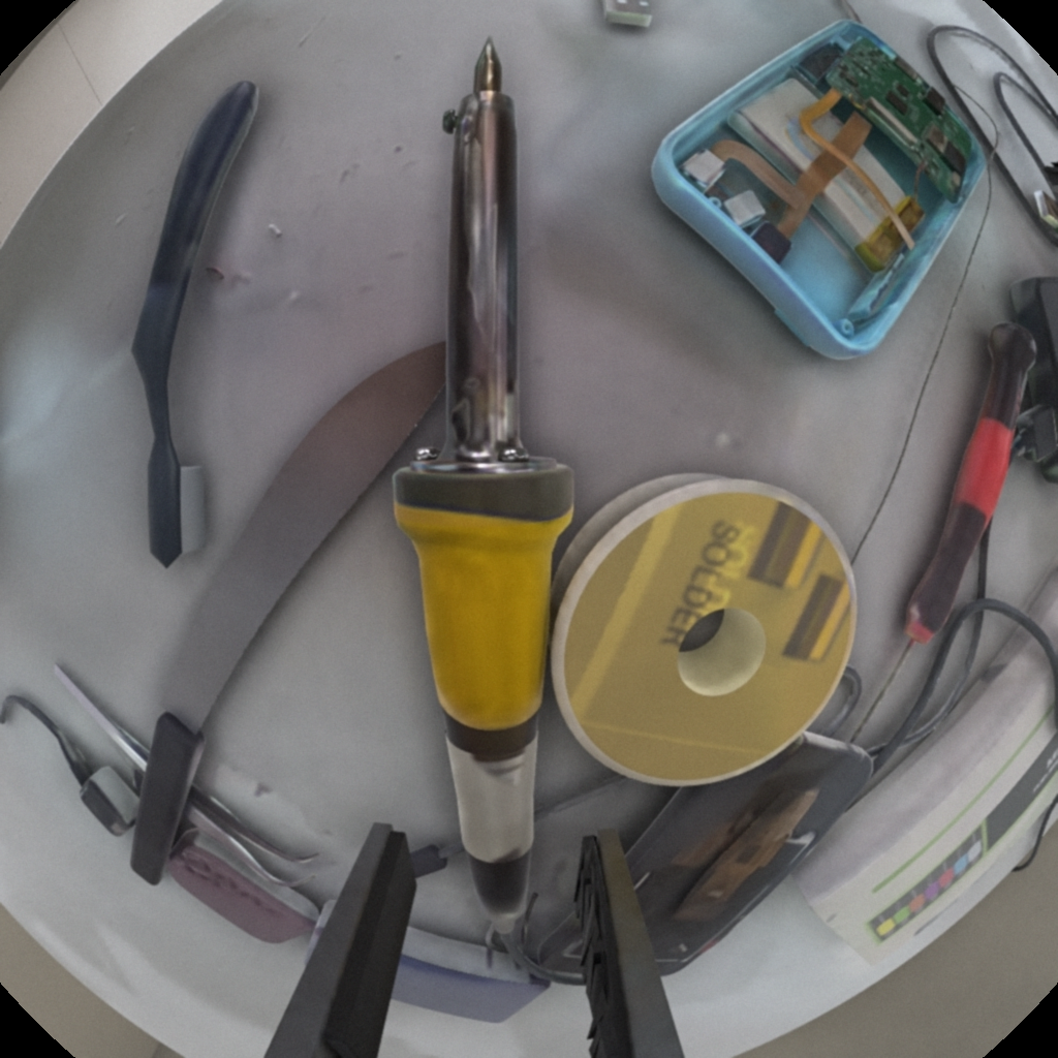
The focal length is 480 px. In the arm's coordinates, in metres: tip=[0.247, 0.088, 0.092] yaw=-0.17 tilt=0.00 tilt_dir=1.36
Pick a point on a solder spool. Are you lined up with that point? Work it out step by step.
Solder spool: at (739, 698)
Spot straight below the gripper: (496, 838)
Offset right in the image ≈ 0.048 m
Offset up in the image ≈ 0.035 m
Image right, in the arm's axes = (cos(yaw), sin(yaw)) = (cos(-0.17), sin(-0.17)) = (0.986, -0.169)
Image up, in the arm's axes = (-sin(yaw), cos(yaw)) = (0.169, 0.986)
Move = offset right · image right + offset up · image up = 0.048 · (0.986, -0.169) + 0.035 · (0.169, 0.986) = (0.053, 0.026) m
Target = tip + move = (0.247, 0.088) + (0.053, 0.026) = (0.300, 0.114) m
Length of the move = √(0.053² + 0.026²) = 0.059 m
Lined up (within 0.02 m)? 0.059 ≥ 0.02, so no
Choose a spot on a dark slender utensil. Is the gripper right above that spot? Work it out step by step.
Dark slender utensil: at (204, 184)
Spot straight below the gripper: (496, 838)
Offset right in the image ≈ -0.068 m
Offset up in the image ≈ 0.148 m
Image right, in the arm's axes = (cos(yaw), sin(yaw)) = (cos(-0.17), sin(-0.17)) = (0.986, -0.169)
Image up, in the arm's axes = (-sin(yaw), cos(yaw)) = (0.169, 0.986)
Move = offset right · image right + offset up · image up = -0.068 · (0.986, -0.169) + 0.148 · (0.169, 0.986) = (-0.042, 0.157) m
Target = tip + move = (0.247, 0.088) + (-0.042, 0.157) = (0.205, 0.245) m
Length of the move = √((-0.042)² + 0.157²) = 0.163 m
Lined up (within 0.02 m)? 0.163 ≥ 0.02, so no
